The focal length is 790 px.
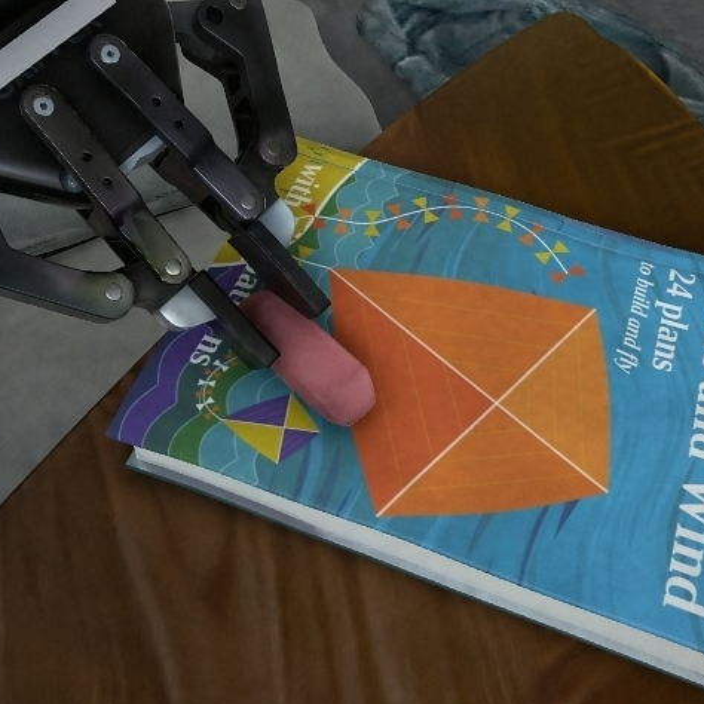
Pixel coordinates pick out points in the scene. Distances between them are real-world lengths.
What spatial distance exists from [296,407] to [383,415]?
0.099 feet

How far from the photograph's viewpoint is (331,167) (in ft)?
1.109

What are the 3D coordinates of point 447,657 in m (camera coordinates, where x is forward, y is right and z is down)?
(0.261, 0.032, 0.101)

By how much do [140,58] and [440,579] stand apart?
7.67 inches

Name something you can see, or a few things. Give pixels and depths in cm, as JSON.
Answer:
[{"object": "pink block", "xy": [334, 373], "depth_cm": 26.2}]

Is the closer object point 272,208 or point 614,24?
point 272,208

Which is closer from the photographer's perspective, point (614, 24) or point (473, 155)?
point (473, 155)

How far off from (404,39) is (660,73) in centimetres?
37.5

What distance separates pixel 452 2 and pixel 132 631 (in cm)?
118.4

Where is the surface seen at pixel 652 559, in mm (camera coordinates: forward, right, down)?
(247, 94, 65)

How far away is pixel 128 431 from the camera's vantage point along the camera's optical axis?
265 mm

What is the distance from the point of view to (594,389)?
0.281 m

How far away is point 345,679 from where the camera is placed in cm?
25.6

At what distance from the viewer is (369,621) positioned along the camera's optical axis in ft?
0.873

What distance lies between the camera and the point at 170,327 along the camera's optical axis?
0.256 meters

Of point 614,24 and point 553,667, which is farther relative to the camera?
point 614,24

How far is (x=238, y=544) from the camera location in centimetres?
27.9

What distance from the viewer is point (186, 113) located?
0.240 m
